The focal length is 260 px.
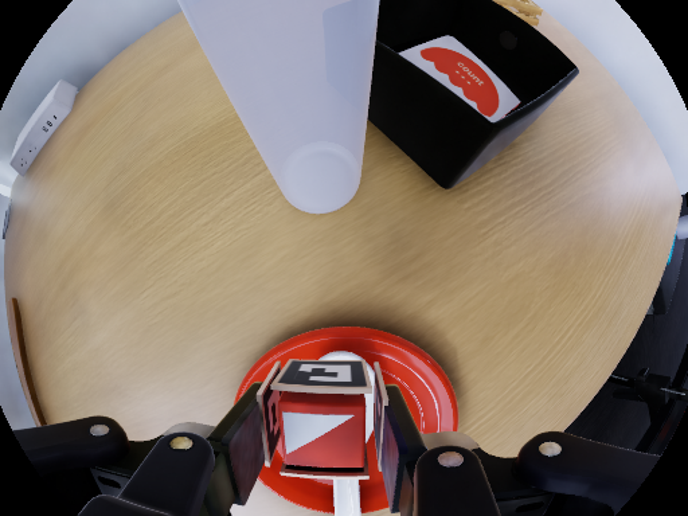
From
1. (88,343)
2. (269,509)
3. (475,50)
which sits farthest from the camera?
(475,50)

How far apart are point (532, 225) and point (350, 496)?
219 mm

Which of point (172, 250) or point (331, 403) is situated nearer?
point (331, 403)

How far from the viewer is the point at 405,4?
133mm

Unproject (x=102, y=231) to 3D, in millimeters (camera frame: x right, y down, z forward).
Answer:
(-219, -24, 160)

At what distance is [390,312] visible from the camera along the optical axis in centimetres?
14.6

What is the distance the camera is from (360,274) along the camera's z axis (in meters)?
0.150

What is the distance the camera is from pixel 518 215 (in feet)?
0.505

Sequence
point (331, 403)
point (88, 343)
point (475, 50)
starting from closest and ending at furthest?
1. point (331, 403)
2. point (88, 343)
3. point (475, 50)

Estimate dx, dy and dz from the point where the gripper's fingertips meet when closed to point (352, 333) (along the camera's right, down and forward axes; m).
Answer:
(0.011, -0.013, 0.054)

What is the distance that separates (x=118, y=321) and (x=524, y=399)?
31.4 cm

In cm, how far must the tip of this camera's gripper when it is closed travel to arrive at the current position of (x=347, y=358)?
4.6

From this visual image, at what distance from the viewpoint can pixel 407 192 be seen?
158 millimetres

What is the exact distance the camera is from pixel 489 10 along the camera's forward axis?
0.423 feet

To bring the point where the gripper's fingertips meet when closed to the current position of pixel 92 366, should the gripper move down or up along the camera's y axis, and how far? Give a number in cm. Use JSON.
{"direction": "down", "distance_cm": 4.7}

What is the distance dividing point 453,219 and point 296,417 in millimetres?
143

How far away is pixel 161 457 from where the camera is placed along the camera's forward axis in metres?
0.027

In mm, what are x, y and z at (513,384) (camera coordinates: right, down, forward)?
(116, 87, 135)

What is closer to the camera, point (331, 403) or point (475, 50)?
point (331, 403)

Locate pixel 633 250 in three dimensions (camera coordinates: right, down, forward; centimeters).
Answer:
(30.5, -0.8, 14.6)

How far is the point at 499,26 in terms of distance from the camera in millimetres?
137

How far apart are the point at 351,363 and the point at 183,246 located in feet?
0.464

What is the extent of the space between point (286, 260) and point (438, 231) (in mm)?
95

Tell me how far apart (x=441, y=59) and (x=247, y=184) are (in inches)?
6.94

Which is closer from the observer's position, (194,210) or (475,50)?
(194,210)

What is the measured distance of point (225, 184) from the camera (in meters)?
0.162

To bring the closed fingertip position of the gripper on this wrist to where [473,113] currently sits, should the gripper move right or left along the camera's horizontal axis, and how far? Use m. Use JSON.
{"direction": "right", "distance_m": 0.064}
